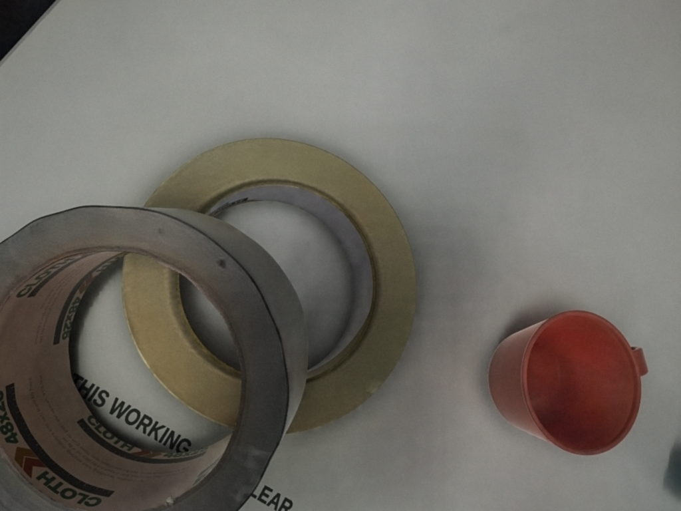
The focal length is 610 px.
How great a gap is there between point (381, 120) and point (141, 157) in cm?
11.2

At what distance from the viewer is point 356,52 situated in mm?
293

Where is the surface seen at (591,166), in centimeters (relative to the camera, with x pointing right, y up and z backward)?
(13.4, 4.8, -32.5)

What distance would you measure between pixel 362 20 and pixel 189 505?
23.0 cm

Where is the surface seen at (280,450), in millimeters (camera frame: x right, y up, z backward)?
(-25, -79, -248)

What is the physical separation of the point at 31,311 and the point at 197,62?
0.435 ft

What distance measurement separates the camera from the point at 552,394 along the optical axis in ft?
0.951

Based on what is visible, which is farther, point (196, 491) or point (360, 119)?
point (360, 119)

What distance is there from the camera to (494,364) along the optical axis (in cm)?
27.1

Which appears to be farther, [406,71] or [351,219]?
[406,71]

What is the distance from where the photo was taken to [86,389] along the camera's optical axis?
0.754ft

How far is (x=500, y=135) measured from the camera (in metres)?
0.310

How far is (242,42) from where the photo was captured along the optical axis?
10.86 inches

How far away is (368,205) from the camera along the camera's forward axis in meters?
0.253

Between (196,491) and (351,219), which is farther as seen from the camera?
(351,219)

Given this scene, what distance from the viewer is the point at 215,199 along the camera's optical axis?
23.4cm

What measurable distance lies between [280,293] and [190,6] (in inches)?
6.07
